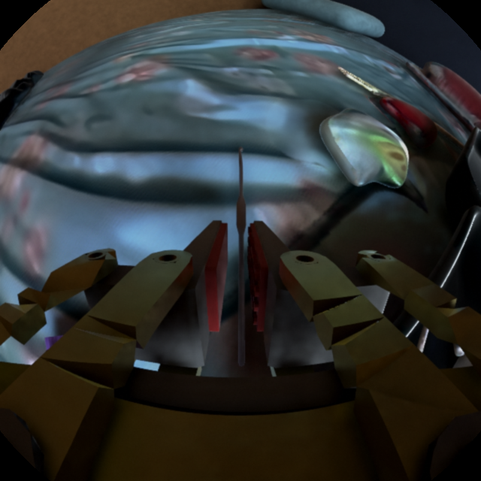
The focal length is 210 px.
**Question:** Work out how far left or right the dark red rounded block at (418, 128) is from the claw. In cm, please.
**Answer:** Right by 20.2 cm

**Question:** Is the small translucent packet leftward or rightward of the gripper?
**Answer:** Right

**Question:** sideways offset the thin rod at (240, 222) vs gripper
In cm, please.
**Answer:** Right by 0.2 cm

**Question:** Please state the horizontal and vertical adjustment that aligns the gripper's axis with the cream back scratcher at (372, 89). In cm, please.
**Answer:** Right by 18.0 cm, then up by 17.1 cm

**Question:** How should I move — left/right, up/down — so the gripper aims at the spot at (328, 119)? In cm, please.
**Answer:** Right by 7.3 cm, then up by 8.6 cm

**Question:** what in-plane offset gets the end effector aligned with the spot at (400, 176) in the wrist cam view
In cm, please.
**Answer:** Right by 12.1 cm, then up by 4.4 cm

